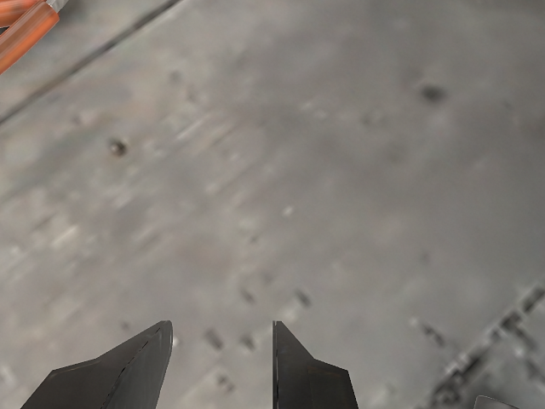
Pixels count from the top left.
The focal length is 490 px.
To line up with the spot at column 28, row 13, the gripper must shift left.
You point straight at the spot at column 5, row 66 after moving 0.089 m to the left and 0.065 m up.
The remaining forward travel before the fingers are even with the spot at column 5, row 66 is 0.086 m.
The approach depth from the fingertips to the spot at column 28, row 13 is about 0.093 m.
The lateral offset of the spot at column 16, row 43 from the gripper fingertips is 0.085 m to the left.
